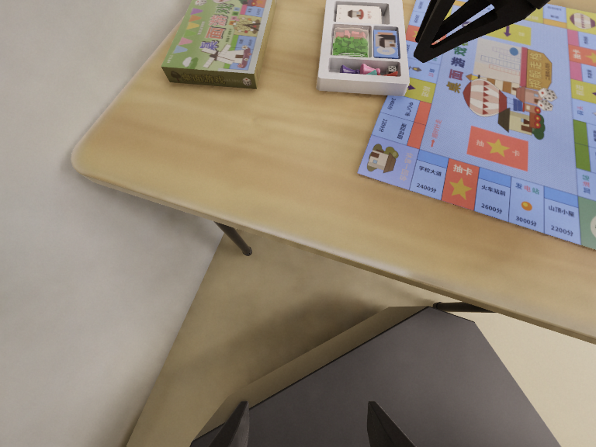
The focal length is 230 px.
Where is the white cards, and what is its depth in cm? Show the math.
Location: (344, 14)
Edge pixels: (336, 13), (380, 15)
Apparent size = √((380 - 336)² + (15 - 13)²) = 44 px
Real size ≈ 6.3 cm
Distance = focal length × real size / apparent size = 230 × 6.3 / 44 = 32.9 cm
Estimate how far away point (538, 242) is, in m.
0.224
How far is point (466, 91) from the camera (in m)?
0.292
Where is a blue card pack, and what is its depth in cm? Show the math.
Location: (385, 46)
Edge pixels: (373, 44), (397, 44)
Apparent size = 397 - 373 = 24 px
Real size ≈ 3.1 cm
Distance = focal length × real size / apparent size = 230 × 3.1 / 24 = 29.7 cm
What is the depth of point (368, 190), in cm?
24.4
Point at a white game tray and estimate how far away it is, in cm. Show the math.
Location: (328, 81)
Edge pixels: (321, 43), (406, 48)
Apparent size = √((406 - 321)² + (48 - 43)²) = 85 px
Real size ≈ 11.2 cm
Distance = focal length × real size / apparent size = 230 × 11.2 / 85 = 30.3 cm
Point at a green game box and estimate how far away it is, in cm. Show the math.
Location: (237, 45)
Edge pixels: (174, 37), (266, 44)
Apparent size = √((266 - 174)² + (44 - 37)²) = 92 px
Real size ≈ 12.1 cm
Distance = focal length × real size / apparent size = 230 × 12.1 / 92 = 30.2 cm
